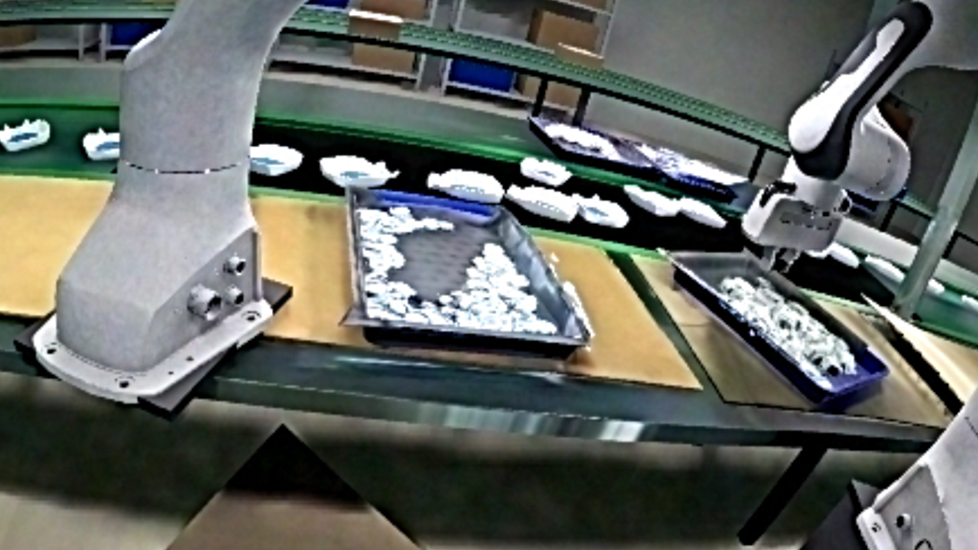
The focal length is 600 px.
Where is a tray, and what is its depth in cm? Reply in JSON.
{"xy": [478, 346], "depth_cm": 55.5}
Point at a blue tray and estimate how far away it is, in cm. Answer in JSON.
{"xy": [864, 373], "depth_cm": 72.9}
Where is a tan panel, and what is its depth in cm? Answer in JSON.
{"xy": [742, 384], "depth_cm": 62.5}
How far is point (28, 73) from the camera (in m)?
1.229
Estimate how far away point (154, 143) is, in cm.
39.1
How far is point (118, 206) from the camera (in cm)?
41.9
